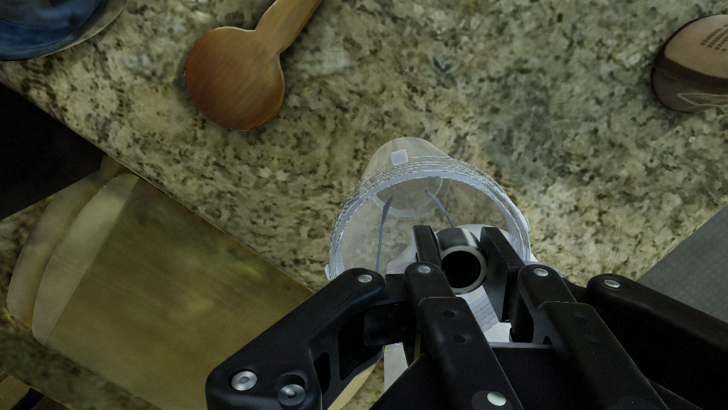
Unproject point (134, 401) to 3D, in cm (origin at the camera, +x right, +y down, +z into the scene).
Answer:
(-33.9, 28.8, 60.4)

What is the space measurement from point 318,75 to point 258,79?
4.7cm

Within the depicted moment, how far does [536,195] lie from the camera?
35.3 centimetres

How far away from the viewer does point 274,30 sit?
11.75 inches

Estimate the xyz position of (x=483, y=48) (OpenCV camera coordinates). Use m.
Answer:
(0.091, -0.120, 0.314)

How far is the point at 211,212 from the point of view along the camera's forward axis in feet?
1.208

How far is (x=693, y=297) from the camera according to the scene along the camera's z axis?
4.852 ft

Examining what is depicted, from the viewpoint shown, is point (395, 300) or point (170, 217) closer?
point (395, 300)

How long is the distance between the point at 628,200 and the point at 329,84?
0.271 metres

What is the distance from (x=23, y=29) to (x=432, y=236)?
13.47 inches

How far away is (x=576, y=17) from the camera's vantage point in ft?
0.998

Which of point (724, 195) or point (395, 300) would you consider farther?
point (724, 195)

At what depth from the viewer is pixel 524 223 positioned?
19.6 cm

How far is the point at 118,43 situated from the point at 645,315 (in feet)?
1.229

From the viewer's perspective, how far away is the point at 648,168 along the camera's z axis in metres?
0.342

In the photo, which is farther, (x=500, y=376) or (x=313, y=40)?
(x=313, y=40)

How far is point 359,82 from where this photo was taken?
325mm
